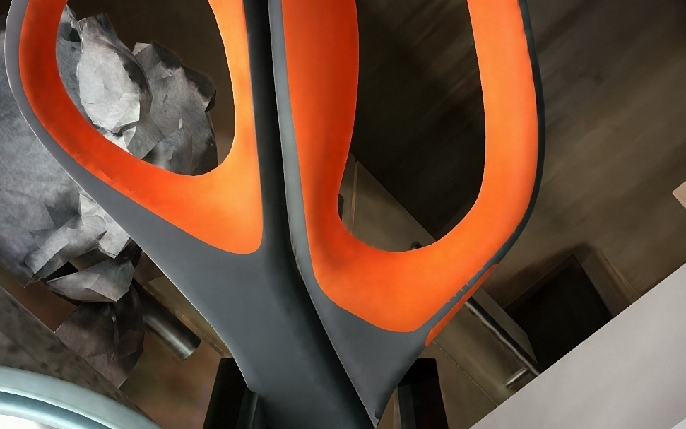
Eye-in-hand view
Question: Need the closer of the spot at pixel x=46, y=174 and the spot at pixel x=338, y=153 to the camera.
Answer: The spot at pixel x=338, y=153

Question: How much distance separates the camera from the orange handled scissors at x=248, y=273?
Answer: Around 12.5 centimeters

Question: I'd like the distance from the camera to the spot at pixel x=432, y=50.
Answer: Around 106.6 centimeters

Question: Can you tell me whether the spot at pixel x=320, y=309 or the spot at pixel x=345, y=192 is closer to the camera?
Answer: The spot at pixel x=320, y=309

